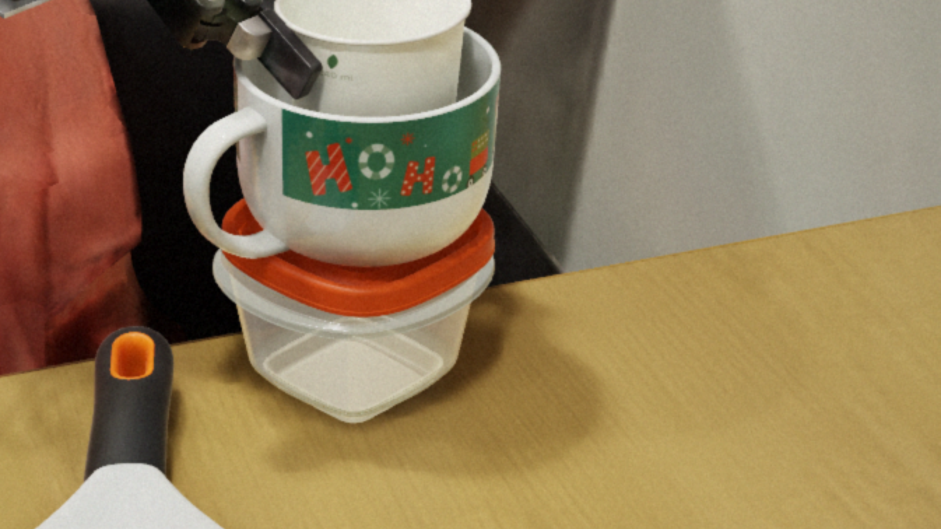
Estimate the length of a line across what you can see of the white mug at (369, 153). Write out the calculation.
True span ≈ 14.0 cm
Endpoints: (183, 177), (494, 137)
Span in pixels = √((494 − 183)² + (177 − 137)²) = 314 px
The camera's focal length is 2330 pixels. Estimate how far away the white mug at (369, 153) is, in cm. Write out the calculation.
Distance from the camera = focal length × true span / span in pixels = 2330 × 14.0 / 314 = 103.9 cm
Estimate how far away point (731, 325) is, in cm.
117.2
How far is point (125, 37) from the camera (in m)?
1.353
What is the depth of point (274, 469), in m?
1.064
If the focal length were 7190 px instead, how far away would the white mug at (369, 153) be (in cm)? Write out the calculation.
Distance from the camera = focal length × true span / span in pixels = 7190 × 14.0 / 314 = 320.6 cm
